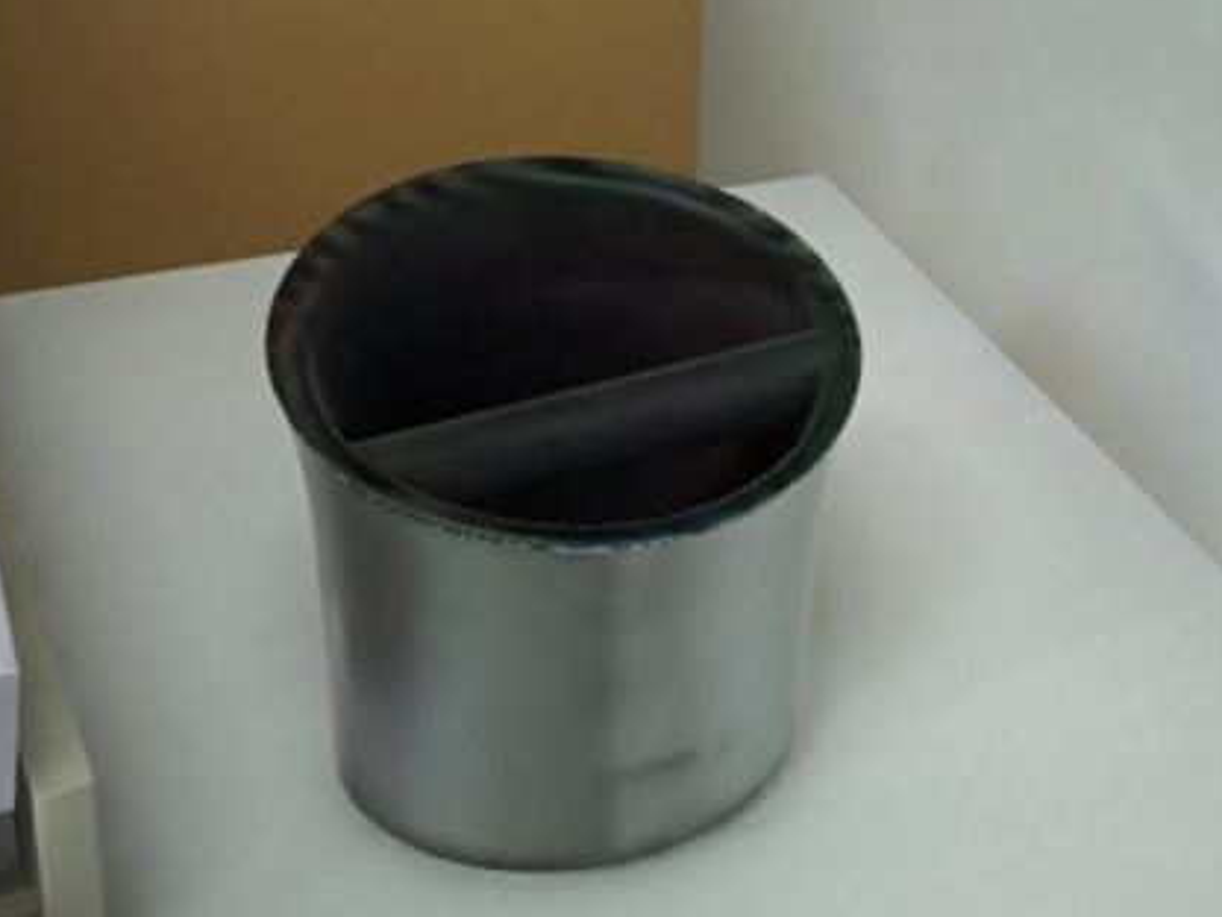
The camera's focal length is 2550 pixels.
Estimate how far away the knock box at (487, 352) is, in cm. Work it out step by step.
True size ≈ 18.7 cm
Edges: (265, 352), (859, 352)
Size in pixels = 859 - 265 = 594 px
Distance from the camera = focal length * true size / size in pixels = 2550 * 18.7 / 594 = 80.3 cm
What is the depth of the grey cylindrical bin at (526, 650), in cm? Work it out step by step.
True size ≈ 15.5 cm
Edges: (323, 643), (804, 661)
Size in pixels = sqrt((804 - 323)^2 + (661 - 643)^2) = 481 px
Distance from the camera = focal length * true size / size in pixels = 2550 * 15.5 / 481 = 82.2 cm
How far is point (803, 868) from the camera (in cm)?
82.7
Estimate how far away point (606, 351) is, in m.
0.889
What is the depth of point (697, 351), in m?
0.883
